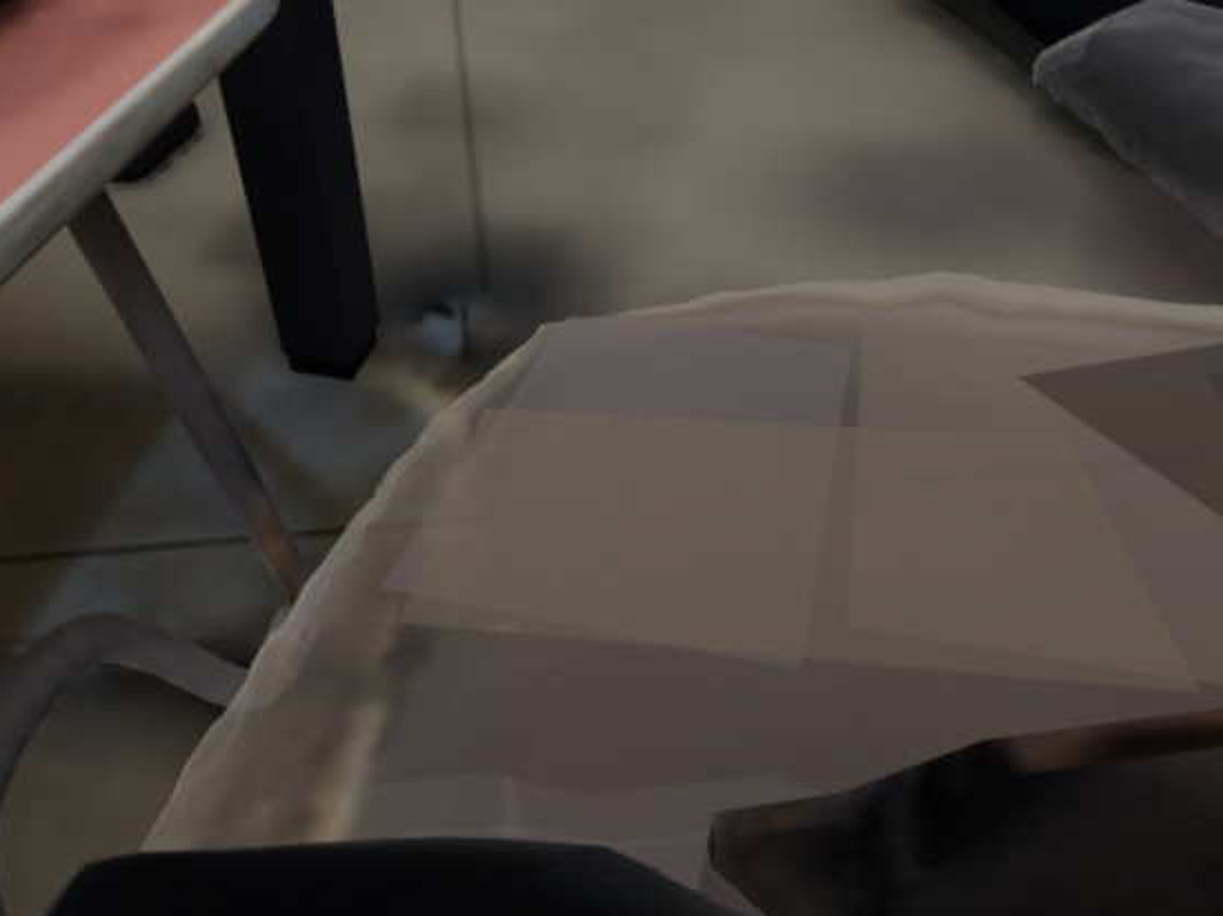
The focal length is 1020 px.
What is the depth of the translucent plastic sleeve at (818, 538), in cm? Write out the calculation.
Physical span: about 21.4 cm
Edges: (444, 505), (1133, 566)
Span in pixels = sqrt((1133 - 444)^2 + (566 - 505)^2) = 692 px
Depth = focal length * physical span / span in pixels = 1020 * 21.4 / 692 = 31.5 cm
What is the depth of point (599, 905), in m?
0.160
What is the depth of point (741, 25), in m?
0.922
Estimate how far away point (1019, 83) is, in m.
0.816
